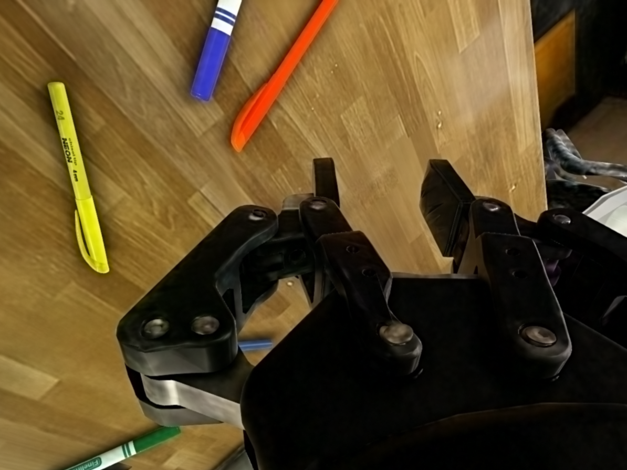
Relative to the jaws, the side-to-side position of the orange marker seen at 300,48 is 0.03 meters to the left.
The left/right displacement of the white marker seen at 96,461 relative to the tool tip is 0.23 meters to the left.
The gripper's remaining advance to be level with the orange marker seen at 300,48 is 0.18 meters.
The fingertips lie closer to one of the surface at 19,187 and the surface at 206,13: the surface at 206,13.
